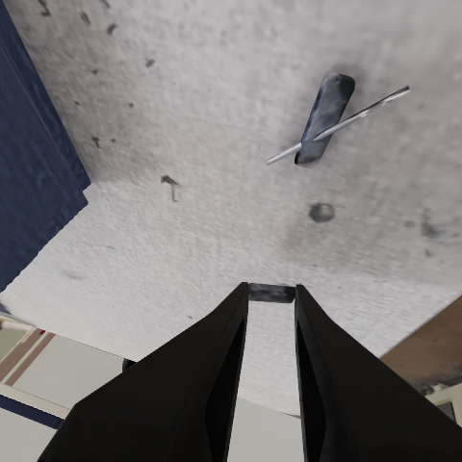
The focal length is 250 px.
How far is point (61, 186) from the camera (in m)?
0.100
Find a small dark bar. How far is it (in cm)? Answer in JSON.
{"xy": [335, 82], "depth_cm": 6.5}
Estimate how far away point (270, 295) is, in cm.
11.3
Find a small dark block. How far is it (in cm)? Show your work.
Position in the image: (257, 293)
Edge pixels: (248, 291), (295, 294)
Size in pixels = sqrt((295 - 248)^2 + (294 - 291)^2) = 47 px
True size ≈ 2.1 cm
Distance from the camera = focal length * true size / size in pixels = 250 * 2.1 / 47 = 11.2 cm
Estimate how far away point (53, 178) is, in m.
0.097
